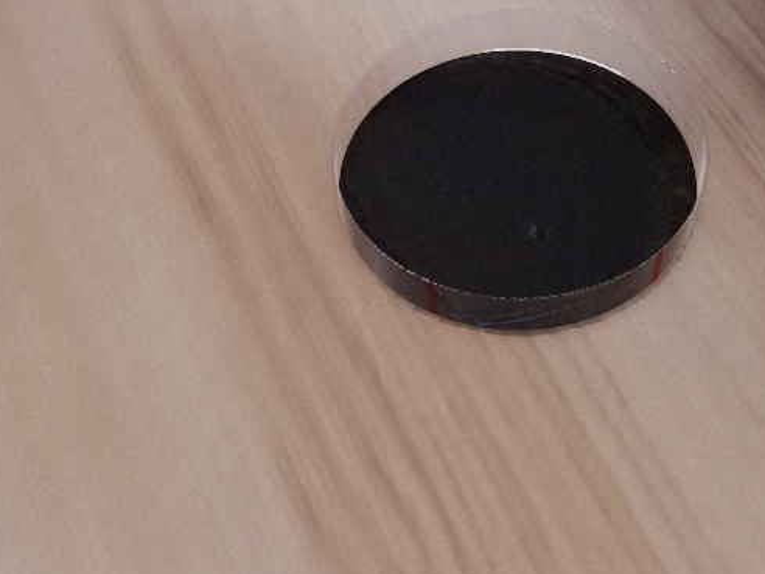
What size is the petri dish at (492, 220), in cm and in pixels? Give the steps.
Actual size ≈ 9.0 cm
Edge pixels: (331, 171), (709, 171)
Apparent size = 709 - 331 = 378 px
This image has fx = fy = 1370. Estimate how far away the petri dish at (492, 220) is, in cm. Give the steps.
Distance = focal length * actual size / apparent size = 1370 * 9.0 / 378 = 32.6 cm
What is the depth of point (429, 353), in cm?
30.7
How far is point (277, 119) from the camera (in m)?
0.34
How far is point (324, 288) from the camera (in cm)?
31.8
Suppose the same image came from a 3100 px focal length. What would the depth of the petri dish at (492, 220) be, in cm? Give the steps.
Distance = focal length * actual size / apparent size = 3100 * 9.0 / 378 = 73.8 cm
